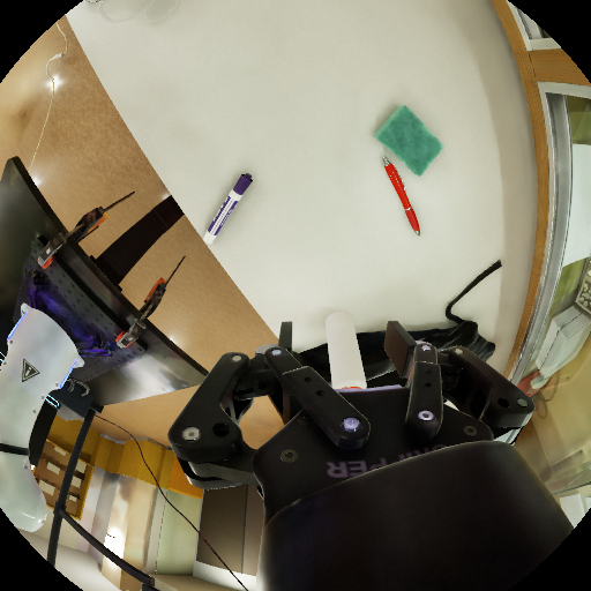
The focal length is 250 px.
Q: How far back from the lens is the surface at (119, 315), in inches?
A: 14.7
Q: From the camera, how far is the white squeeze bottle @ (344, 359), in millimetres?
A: 369
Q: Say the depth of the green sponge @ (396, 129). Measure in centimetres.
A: 24.8
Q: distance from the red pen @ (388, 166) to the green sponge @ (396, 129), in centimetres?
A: 5.3
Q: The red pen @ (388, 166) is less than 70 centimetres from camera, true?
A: Yes
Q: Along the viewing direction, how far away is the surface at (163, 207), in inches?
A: 24.8
